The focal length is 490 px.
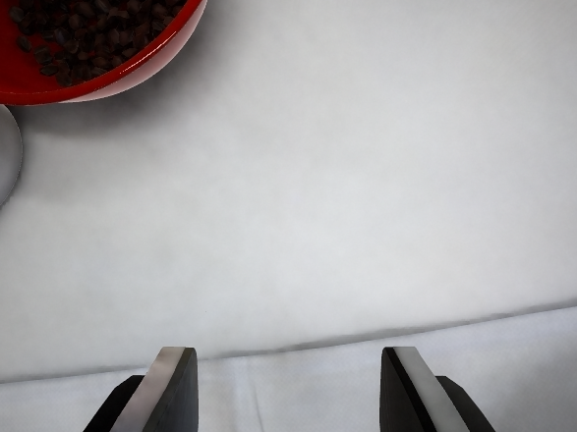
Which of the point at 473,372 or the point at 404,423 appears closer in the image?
the point at 404,423

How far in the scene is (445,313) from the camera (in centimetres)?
22.0

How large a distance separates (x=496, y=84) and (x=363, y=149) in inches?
2.80

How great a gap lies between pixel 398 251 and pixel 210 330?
0.097 m

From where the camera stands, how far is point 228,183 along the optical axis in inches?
9.68

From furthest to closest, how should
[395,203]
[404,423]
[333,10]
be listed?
1. [333,10]
2. [395,203]
3. [404,423]

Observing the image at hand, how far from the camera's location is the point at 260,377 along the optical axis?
0.223 meters

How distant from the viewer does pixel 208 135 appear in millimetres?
252

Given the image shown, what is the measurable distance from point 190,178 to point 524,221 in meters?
0.162

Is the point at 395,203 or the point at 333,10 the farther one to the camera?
the point at 333,10

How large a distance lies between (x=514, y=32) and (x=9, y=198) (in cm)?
27.4

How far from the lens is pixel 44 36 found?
0.265 metres

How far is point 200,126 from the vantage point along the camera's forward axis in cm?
25.4

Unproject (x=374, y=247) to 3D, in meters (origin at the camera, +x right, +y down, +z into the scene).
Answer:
(0.040, 0.015, 0.230)

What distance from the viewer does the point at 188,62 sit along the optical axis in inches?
10.31

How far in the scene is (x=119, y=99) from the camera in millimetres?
263

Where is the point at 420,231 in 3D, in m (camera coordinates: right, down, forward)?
(0.062, 0.007, 0.229)
